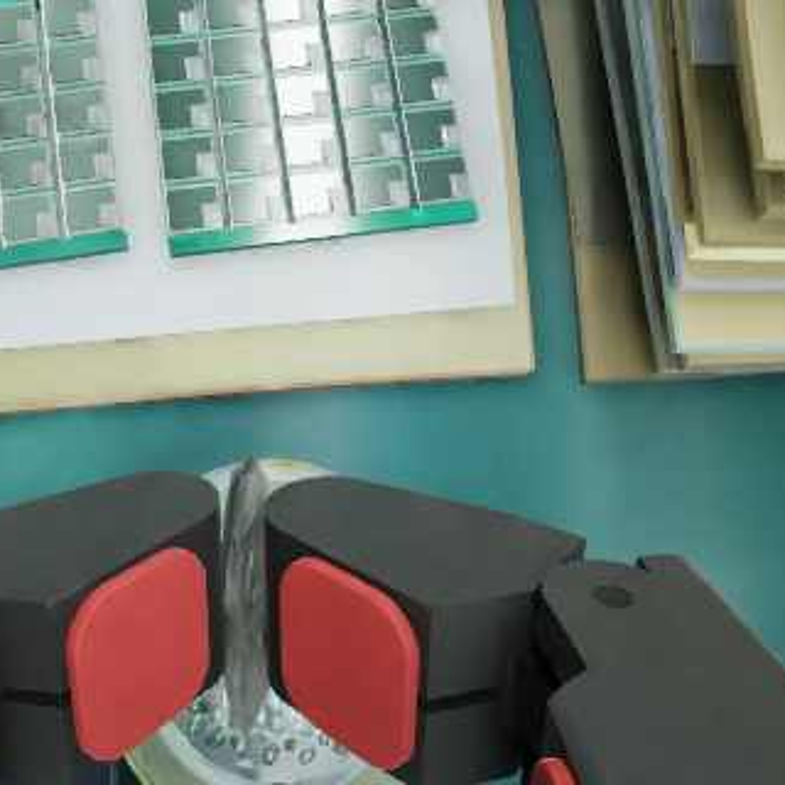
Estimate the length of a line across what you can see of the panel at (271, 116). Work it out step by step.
Physical span ≈ 10.2 cm
Endpoints: (155, 129), (450, 97)
Span in the image = √((450 - 155)² + (129 - 97)²) = 297 px
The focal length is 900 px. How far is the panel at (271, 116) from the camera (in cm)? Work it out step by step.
Distance from the camera = focal length · physical span / span in the image = 900 · 10.2 / 297 = 30.9 cm
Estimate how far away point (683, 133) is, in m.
0.232
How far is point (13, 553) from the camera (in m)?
0.154
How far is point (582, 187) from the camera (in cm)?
30.8
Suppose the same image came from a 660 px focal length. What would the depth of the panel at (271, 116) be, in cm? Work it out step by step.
Distance from the camera = focal length · physical span / span in the image = 660 · 10.2 / 297 = 22.7 cm
